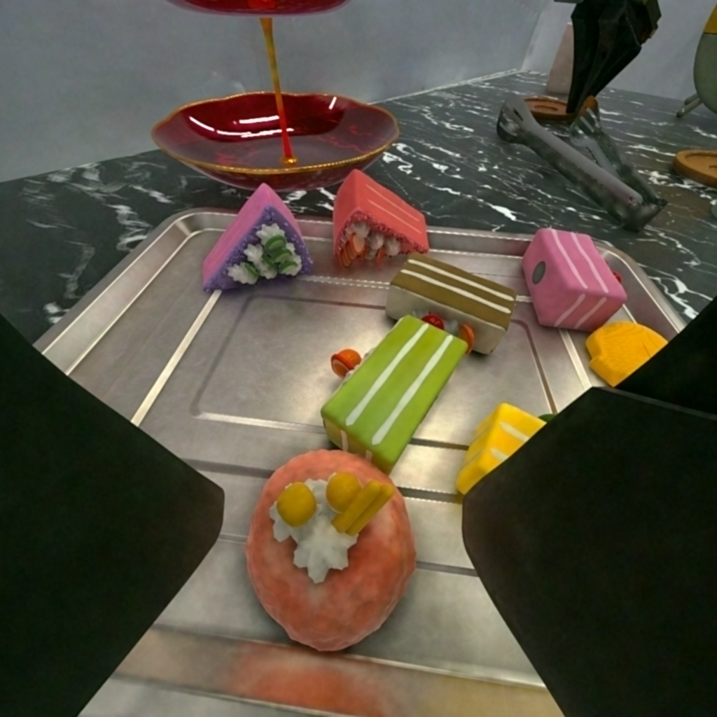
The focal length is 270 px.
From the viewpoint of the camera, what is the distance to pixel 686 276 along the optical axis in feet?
0.67

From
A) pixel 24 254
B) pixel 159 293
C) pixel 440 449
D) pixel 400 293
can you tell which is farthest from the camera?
pixel 24 254

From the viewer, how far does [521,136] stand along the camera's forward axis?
34.1cm

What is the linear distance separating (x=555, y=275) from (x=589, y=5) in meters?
0.45

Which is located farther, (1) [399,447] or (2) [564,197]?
(2) [564,197]

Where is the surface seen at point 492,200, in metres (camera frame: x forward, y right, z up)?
(0.269, 0.133, 0.157)

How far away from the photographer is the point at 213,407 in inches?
5.12

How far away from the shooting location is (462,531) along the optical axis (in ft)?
0.26

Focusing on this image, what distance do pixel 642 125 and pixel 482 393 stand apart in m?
0.63

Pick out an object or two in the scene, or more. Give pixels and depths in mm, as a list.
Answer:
- salmon pink round cake (308,512): 66 mm
- pink purple cake slice (267,232): 155 mm
- pink striped cake (556,265): 158 mm
- green striped cake (375,389): 106 mm
- red cake slice (372,234): 177 mm

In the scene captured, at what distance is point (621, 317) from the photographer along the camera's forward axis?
0.17 meters

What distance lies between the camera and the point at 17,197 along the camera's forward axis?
0.25 metres

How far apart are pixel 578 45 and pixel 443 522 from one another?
24.33 inches

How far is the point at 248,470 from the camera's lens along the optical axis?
11.4 centimetres

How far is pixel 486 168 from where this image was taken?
0.32 meters

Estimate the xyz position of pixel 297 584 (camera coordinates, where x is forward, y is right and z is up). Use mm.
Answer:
(70, -16, -58)

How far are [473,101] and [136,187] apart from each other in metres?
0.58

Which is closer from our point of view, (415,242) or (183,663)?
(183,663)
